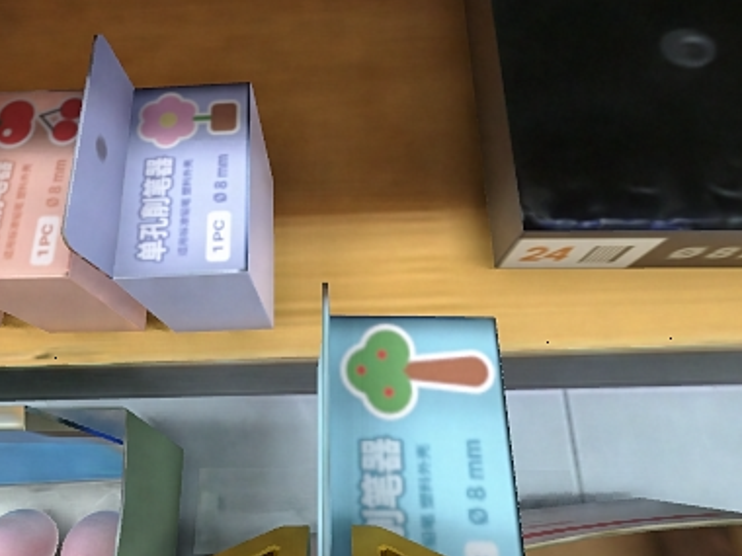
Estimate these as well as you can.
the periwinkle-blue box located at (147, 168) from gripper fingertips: 98 mm
